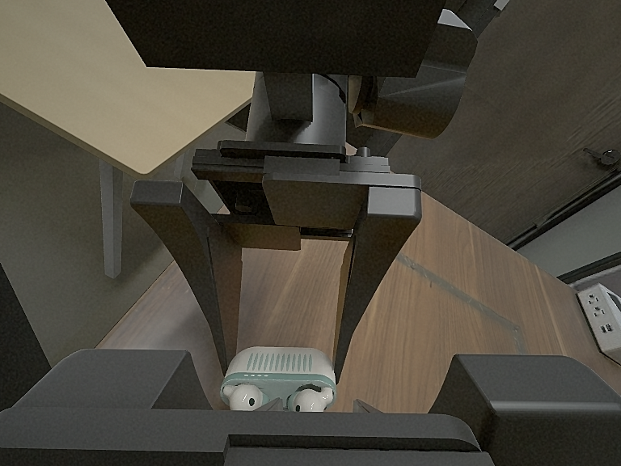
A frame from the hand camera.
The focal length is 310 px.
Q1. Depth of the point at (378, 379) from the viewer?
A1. approximately 31.6 cm

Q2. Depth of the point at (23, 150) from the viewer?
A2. approximately 123.9 cm

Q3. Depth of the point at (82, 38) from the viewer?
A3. approximately 84.2 cm

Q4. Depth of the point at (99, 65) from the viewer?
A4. approximately 80.6 cm

